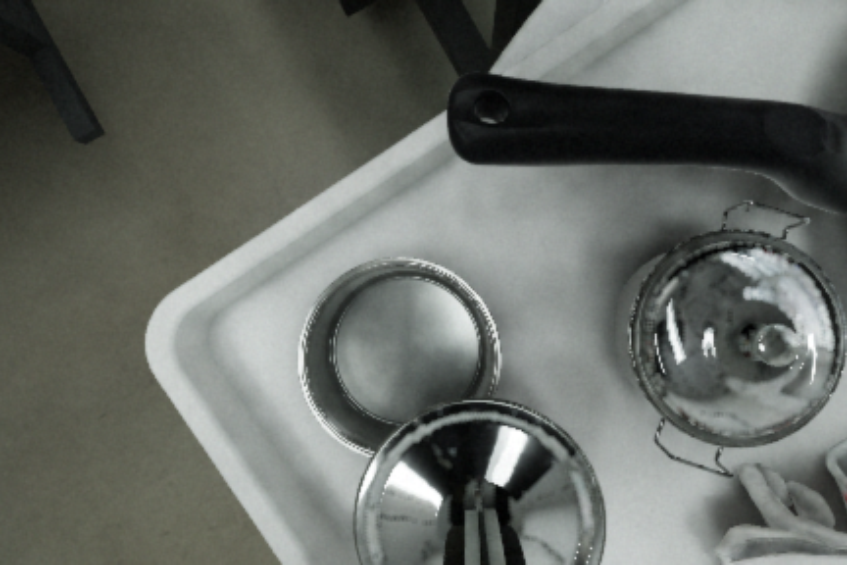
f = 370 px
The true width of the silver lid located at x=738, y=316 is 8.9 cm.
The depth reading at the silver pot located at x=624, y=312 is 18.8 cm.
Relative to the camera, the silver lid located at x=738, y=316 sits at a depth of 15.7 cm.
